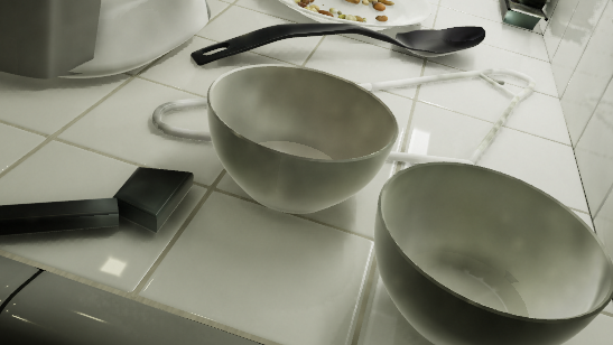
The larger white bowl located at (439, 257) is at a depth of 0.36 m.
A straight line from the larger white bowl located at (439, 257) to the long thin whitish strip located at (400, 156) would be 0.11 m long.
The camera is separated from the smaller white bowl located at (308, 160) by 0.32 m.
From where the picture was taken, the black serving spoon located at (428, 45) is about 0.67 m away.
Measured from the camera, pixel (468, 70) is 0.65 m away.
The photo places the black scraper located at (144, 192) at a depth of 0.34 m.
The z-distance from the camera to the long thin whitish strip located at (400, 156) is 0.45 m.
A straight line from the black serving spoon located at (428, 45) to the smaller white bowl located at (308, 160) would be 0.40 m long.
